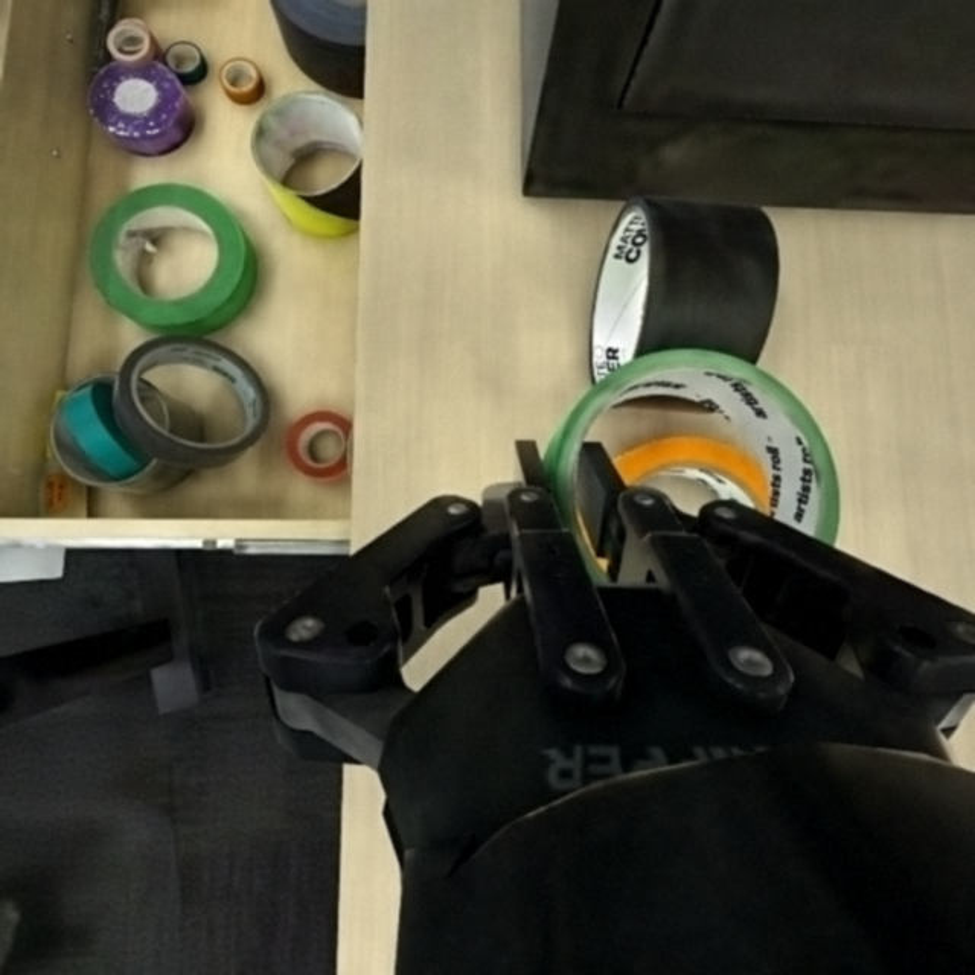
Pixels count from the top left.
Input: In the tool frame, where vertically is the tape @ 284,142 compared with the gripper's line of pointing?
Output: Up: 0.130 meters.
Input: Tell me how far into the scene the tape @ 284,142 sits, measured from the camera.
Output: 0.413 meters.
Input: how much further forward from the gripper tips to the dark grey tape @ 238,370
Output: 0.236 meters.
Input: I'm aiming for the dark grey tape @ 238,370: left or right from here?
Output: Left.
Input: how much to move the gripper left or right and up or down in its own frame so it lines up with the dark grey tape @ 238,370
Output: Left: 0.207 meters, down: 0.028 meters.
